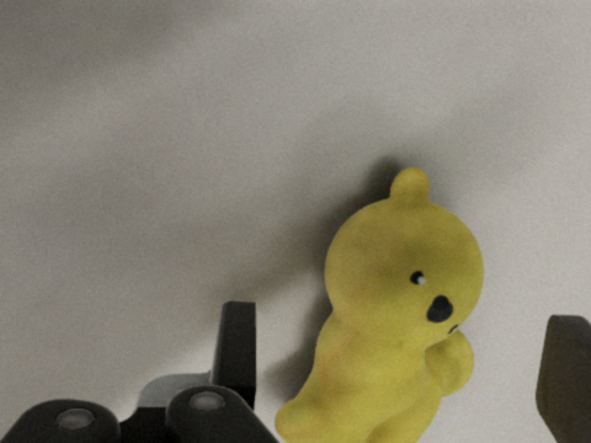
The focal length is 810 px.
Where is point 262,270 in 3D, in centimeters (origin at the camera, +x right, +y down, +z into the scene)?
(-1.0, 1.4, 23.6)

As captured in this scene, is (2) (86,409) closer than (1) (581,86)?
Yes

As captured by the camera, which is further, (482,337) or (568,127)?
(482,337)

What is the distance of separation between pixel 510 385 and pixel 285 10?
0.175m

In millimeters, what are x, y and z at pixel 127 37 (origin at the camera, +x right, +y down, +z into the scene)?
(-40, -44, 192)

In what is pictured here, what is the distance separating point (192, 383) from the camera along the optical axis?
132mm

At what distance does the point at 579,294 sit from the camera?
1.007 ft

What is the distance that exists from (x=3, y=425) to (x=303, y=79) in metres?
0.124

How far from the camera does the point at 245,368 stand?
13.3cm

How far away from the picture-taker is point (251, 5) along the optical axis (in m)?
0.203

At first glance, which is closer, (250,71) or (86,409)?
(86,409)

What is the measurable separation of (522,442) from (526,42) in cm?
16.3

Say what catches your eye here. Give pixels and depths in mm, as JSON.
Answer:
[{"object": "yellow toy", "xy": [378, 369], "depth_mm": 226}]

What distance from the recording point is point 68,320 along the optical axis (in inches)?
8.39

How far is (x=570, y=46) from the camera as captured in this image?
10.14 inches

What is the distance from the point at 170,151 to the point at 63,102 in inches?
1.21

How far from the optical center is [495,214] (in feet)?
0.889

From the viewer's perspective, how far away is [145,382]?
0.762ft
